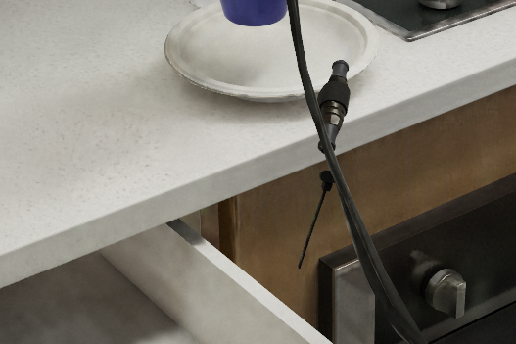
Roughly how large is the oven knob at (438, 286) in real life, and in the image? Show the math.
Real span ≈ 4.0 cm
Edges: (423, 279), (464, 299)
Span in the image = √((464 − 423)² + (299 − 279)²) = 46 px
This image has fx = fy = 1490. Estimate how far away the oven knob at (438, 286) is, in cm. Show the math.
Depth = focal length × real span ÷ span in the image = 1490 × 4.0 ÷ 46 = 129.6 cm
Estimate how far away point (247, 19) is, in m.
1.172
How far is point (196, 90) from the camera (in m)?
1.232
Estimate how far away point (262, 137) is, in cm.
116.2
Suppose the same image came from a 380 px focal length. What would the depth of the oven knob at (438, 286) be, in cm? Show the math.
Depth = focal length × real span ÷ span in the image = 380 × 4.0 ÷ 46 = 33.0 cm
